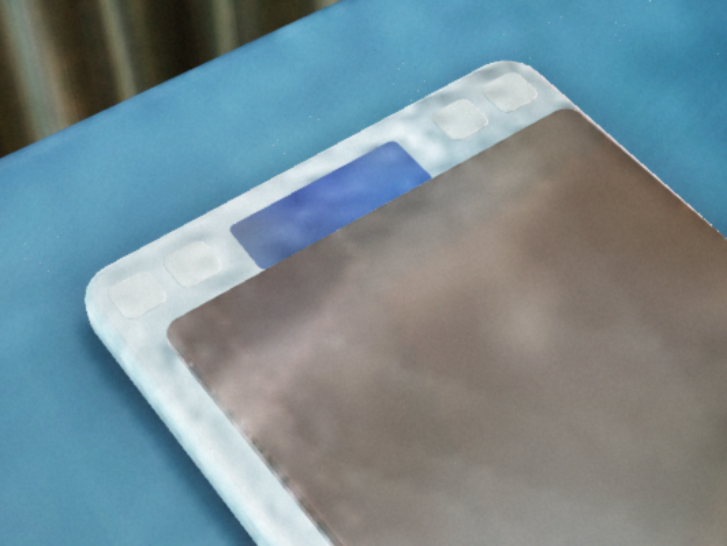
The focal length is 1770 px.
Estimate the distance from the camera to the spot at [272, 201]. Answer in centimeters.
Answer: 34.0 cm
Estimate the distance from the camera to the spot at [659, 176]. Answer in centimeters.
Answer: 35.5 cm
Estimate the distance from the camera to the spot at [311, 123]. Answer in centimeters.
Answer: 36.9 cm
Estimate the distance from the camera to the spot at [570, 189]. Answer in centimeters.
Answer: 33.0 cm
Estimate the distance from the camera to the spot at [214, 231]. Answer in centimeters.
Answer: 33.5 cm
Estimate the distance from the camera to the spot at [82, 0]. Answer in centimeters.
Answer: 79.5 cm
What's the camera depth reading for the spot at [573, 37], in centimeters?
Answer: 38.1 cm
